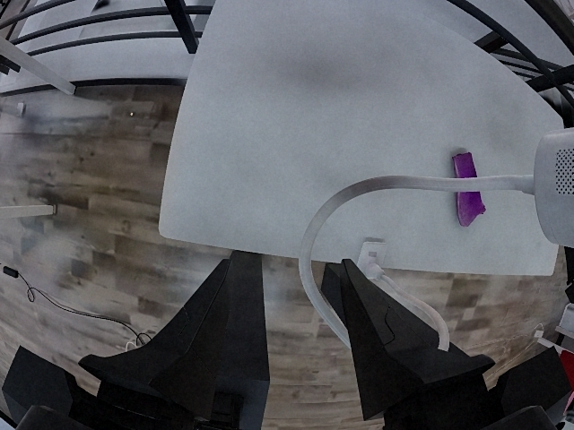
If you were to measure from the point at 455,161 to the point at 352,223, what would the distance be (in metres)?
0.253

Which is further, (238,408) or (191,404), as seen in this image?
(238,408)

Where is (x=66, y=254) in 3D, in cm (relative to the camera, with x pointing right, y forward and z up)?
(-128.4, 108.2, -23.3)

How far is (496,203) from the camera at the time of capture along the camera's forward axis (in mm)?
475

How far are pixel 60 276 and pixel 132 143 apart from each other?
0.943 meters

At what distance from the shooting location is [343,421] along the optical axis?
1.357 m

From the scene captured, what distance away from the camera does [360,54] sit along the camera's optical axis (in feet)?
1.350

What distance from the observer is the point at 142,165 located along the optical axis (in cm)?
110.8

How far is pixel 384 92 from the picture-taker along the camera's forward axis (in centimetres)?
42.2

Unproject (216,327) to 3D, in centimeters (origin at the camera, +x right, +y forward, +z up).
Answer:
(-2.8, 9.3, -4.5)

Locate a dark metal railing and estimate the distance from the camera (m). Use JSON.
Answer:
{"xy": [183, 18], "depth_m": 0.704}

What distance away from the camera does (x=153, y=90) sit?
3.553ft

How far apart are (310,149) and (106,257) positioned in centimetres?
127.4

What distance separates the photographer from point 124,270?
44.55 inches

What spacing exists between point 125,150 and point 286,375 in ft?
4.966

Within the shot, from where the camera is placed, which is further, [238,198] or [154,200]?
[154,200]

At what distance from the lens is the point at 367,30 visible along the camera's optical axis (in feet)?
1.341

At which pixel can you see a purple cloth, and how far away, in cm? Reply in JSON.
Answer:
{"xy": [471, 208], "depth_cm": 43.6}

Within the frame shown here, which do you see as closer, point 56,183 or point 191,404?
point 191,404
